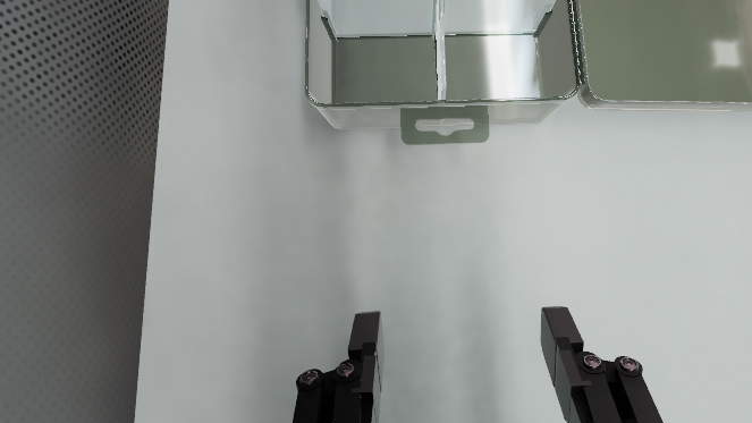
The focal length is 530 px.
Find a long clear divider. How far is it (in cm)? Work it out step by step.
Pixel: (467, 13)
Endpoints: (321, 11), (555, 0)
Size in pixels = sqrt((555 - 321)^2 + (11 - 0)^2) = 234 px
Real size ≈ 11.0 cm
Depth = focal length * real size / size in pixels = 530 * 11.0 / 234 = 24.9 cm
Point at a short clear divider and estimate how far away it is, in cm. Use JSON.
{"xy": [442, 89], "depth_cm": 21.8}
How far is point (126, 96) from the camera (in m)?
0.311
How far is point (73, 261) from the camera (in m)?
0.259
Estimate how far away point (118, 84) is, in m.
0.306
